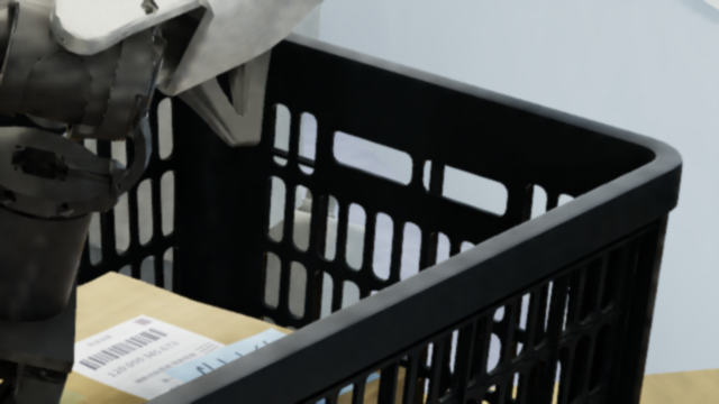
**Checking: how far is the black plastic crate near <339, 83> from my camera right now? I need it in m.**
roughly 1.31 m

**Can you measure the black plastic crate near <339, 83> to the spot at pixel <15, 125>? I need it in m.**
roughly 0.18 m

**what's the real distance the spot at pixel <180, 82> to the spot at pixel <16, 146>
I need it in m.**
roughly 0.08 m

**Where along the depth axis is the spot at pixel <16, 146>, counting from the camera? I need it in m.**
roughly 1.04 m

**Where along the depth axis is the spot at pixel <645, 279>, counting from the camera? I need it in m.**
roughly 1.19 m

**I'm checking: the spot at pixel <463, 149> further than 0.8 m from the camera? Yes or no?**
yes

